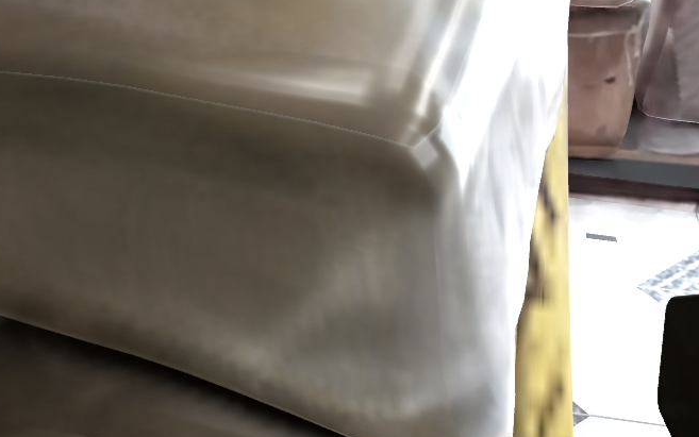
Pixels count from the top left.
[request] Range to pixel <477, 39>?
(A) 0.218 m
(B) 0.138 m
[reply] B
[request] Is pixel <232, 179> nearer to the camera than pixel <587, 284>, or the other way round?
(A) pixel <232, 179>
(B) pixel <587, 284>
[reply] A
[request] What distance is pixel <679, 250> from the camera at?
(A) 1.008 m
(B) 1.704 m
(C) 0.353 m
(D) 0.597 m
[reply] B
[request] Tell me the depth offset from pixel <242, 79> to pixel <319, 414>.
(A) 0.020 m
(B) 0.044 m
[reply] A
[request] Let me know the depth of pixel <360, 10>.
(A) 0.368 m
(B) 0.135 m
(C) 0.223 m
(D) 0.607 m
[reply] B
